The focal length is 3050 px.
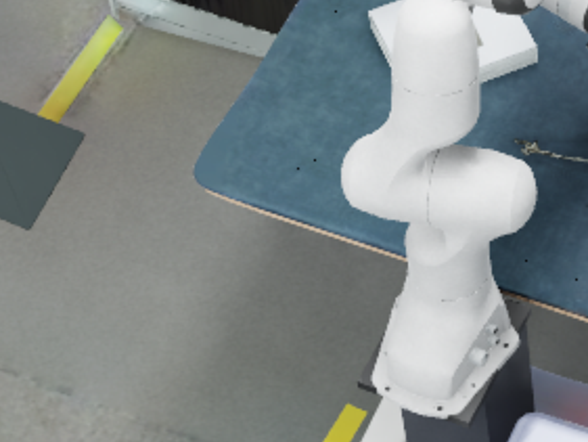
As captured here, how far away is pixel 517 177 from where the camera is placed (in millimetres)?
3912

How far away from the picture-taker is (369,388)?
13.791 ft

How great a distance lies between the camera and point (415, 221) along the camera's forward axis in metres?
3.962

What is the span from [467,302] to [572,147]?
40.2cm

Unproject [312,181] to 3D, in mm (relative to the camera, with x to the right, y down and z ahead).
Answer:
(27, -58, 4424)

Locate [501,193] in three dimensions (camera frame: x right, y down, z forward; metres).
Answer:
(0.265, -0.035, 3.904)

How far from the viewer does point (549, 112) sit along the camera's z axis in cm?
444.5

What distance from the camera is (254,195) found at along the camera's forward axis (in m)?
4.421

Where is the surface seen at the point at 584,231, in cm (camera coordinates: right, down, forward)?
(41.2, 1.5, 431.8)

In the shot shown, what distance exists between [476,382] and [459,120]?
485 millimetres

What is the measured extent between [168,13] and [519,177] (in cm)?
170.8

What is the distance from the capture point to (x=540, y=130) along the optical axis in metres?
4.428

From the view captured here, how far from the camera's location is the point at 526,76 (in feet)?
14.721

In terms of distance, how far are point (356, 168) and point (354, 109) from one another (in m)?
0.545

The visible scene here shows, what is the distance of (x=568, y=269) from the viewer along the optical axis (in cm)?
428.5

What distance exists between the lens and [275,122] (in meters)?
4.492
